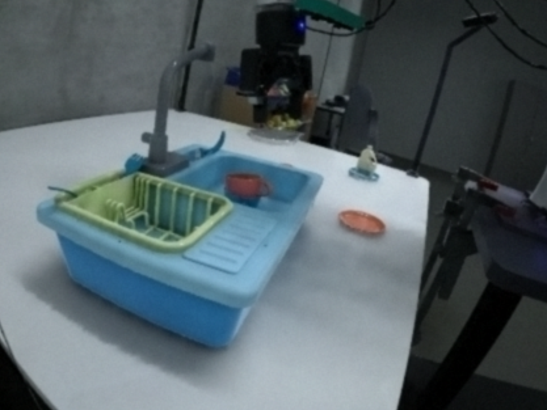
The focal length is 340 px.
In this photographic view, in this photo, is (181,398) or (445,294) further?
(445,294)

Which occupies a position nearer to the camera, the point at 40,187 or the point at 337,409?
the point at 337,409

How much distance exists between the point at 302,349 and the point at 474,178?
56.1 cm

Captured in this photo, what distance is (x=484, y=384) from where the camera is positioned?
0.901 meters

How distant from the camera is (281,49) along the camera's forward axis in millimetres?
441

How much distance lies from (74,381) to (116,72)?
49.60 inches

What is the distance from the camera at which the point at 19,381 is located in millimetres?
802

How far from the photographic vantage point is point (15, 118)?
86.6 centimetres

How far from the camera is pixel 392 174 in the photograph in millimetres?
1096

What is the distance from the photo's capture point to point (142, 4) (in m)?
1.145

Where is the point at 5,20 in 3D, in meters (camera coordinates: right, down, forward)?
(-0.834, -0.558, 0.694)

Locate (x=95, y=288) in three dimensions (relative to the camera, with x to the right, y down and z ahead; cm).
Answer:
(-20.2, 9.6, 33.8)

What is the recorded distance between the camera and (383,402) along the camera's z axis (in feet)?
0.904

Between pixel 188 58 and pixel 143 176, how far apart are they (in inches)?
7.09

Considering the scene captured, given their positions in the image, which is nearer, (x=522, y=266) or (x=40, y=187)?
(x=522, y=266)

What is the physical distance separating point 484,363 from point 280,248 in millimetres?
1518

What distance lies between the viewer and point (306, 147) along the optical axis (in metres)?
1.235
